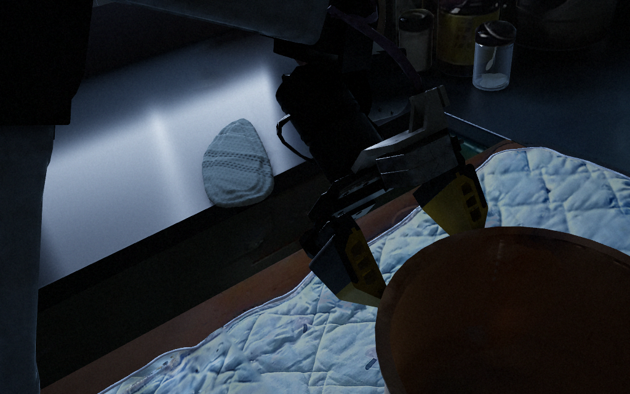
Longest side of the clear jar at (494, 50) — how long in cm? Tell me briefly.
close to 12.6 centimetres
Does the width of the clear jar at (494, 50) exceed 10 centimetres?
Nope.
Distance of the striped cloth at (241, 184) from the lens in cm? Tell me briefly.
I'd estimate 83.6 centimetres.
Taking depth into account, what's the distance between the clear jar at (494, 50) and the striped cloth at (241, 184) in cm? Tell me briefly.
The distance is about 51.7 centimetres.
